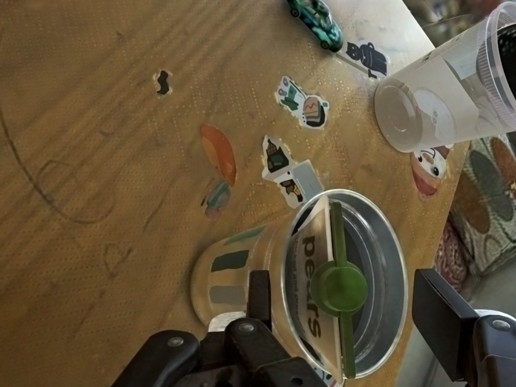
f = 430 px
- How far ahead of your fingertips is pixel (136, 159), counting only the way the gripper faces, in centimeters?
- 14.9cm from the fingertips.
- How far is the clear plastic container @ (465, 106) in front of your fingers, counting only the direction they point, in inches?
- Estimated 9.6in.
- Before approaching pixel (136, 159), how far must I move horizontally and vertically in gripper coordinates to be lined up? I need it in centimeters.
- The gripper should go 11.5cm to the left and 2.4cm up.
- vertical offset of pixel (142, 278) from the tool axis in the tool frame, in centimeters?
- The gripper should go 5.1cm down.
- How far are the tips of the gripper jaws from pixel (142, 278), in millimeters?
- 165mm.
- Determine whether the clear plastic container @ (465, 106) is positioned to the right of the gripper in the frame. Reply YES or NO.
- YES
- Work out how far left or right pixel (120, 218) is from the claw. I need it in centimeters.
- My estimate is 12.2cm to the left.
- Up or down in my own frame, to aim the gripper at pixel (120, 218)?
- For pointing at pixel (120, 218), the required vertical shift in gripper coordinates is down.
